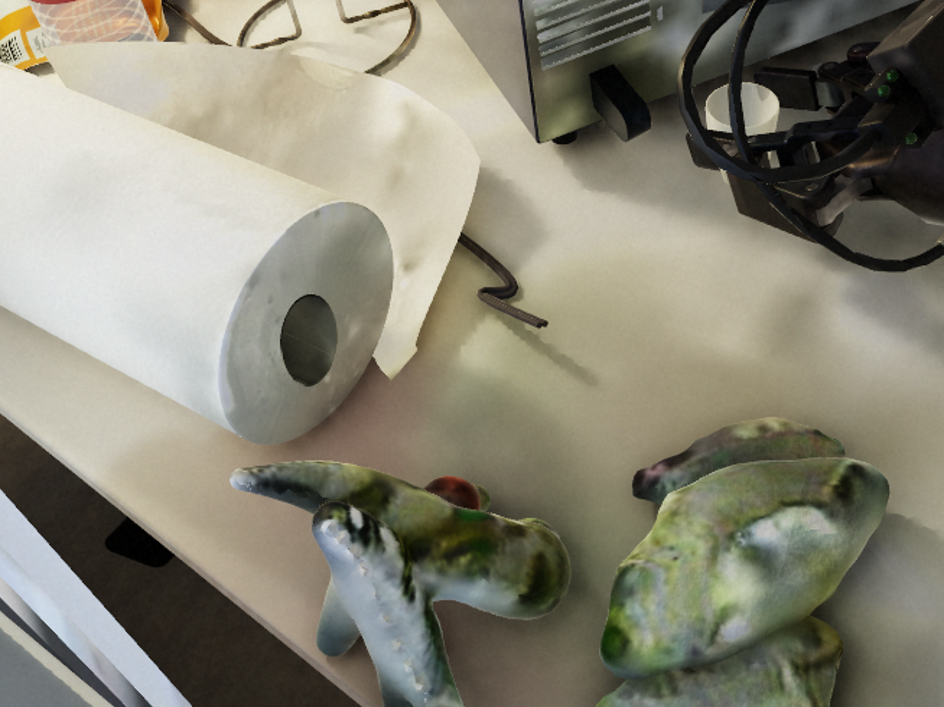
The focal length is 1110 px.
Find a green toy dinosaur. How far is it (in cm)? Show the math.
Location: (389, 603)
Opposite edges: (316, 639), (445, 476)
Apparent size = √((445 - 316)² + (639 - 476)²) = 208 px
Physical size ≈ 8.4 cm
Depth = focal length × physical size / apparent size = 1110 × 8.4 / 208 = 44.8 cm
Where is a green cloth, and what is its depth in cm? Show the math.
Location: (728, 628)
Opposite edges: (626, 557), (831, 597)
Apparent size = √((831 - 626)² + (597 - 557)²) = 209 px
Physical size ≈ 7.9 cm
Depth = focal length × physical size / apparent size = 1110 × 7.9 / 209 = 42.0 cm
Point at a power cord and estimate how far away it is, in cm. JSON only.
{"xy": [488, 296], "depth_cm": 57.7}
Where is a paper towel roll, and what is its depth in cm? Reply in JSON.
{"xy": [153, 183], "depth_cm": 50.1}
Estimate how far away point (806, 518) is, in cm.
43.9
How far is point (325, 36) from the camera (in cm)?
76.9
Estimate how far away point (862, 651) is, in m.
0.439
